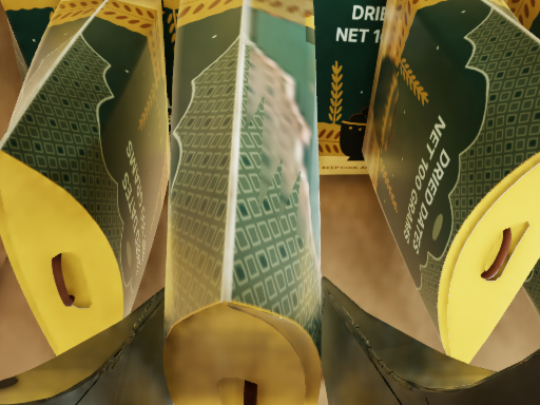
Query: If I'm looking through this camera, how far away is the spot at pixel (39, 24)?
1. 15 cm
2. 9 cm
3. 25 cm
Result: 3.
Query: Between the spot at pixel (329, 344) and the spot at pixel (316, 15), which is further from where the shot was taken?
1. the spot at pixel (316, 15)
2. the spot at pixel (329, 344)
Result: 1.
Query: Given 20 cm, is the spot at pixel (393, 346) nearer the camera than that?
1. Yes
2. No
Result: 1.
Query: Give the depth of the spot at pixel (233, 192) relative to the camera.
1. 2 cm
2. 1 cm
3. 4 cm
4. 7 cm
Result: 4.
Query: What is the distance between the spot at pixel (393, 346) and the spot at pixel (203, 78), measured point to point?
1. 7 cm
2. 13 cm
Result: 1.
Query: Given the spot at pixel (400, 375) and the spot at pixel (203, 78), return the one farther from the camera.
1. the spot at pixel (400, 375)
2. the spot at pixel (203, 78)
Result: 2.
